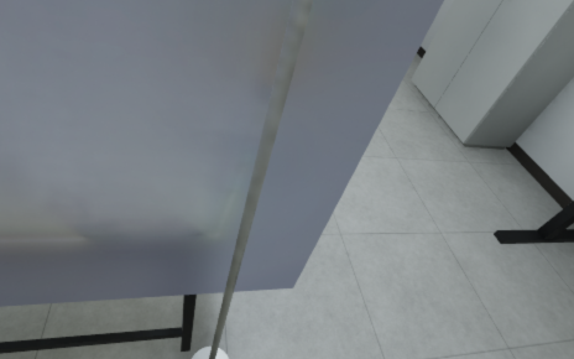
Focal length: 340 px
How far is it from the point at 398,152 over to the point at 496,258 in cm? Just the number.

85

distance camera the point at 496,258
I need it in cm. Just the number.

186

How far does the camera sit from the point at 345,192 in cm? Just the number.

193

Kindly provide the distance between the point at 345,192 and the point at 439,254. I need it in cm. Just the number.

57

